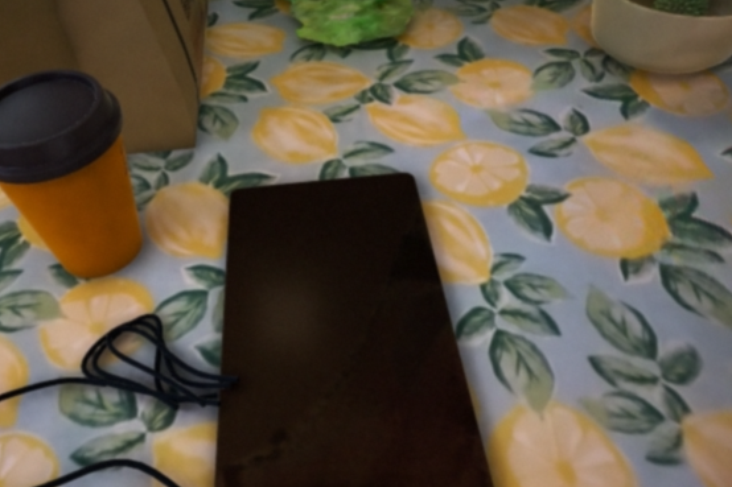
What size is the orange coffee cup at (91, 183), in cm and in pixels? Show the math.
Actual span ~ 13.8 cm
Opposite edges: (4, 84), (142, 242)
Span in pixels = sqrt((142 - 4)**2 + (242 - 84)**2) = 210 px
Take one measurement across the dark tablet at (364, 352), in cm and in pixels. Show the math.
Actual span ~ 14.6 cm
Opposite edges: (220, 358), (458, 349)
Span in pixels = sqrt((458 - 220)**2 + (358 - 349)**2) = 238 px
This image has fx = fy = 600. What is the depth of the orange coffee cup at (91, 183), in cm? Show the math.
Distance from the camera = focal length * actual span / span in pixels = 600 * 13.8 / 210 = 39.4 cm
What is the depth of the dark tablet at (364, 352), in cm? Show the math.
Distance from the camera = focal length * actual span / span in pixels = 600 * 14.6 / 238 = 36.8 cm
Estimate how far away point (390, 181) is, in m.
0.463
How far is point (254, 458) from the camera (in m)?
0.331
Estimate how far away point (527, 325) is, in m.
0.379
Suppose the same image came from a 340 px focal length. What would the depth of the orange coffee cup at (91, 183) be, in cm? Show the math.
Distance from the camera = focal length * actual span / span in pixels = 340 * 13.8 / 210 = 22.3 cm
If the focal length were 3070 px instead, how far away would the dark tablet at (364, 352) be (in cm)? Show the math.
Distance from the camera = focal length * actual span / span in pixels = 3070 * 14.6 / 238 = 188.3 cm
